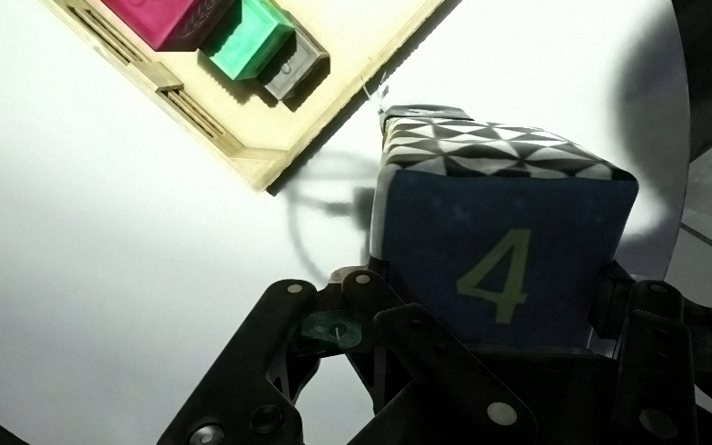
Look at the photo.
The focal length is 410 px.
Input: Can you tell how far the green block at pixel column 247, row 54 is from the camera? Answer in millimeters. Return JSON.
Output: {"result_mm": 302}
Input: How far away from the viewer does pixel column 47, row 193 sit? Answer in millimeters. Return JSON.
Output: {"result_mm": 490}
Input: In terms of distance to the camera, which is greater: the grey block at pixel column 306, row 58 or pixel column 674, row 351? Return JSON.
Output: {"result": "grey block at pixel column 306, row 58"}
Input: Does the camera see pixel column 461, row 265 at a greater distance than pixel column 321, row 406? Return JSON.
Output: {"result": false}
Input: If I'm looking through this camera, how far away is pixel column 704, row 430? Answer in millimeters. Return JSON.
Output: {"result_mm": 69}
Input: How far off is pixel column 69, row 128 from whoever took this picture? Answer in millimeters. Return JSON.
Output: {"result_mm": 457}
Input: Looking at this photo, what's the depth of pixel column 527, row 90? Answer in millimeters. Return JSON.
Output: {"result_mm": 391}
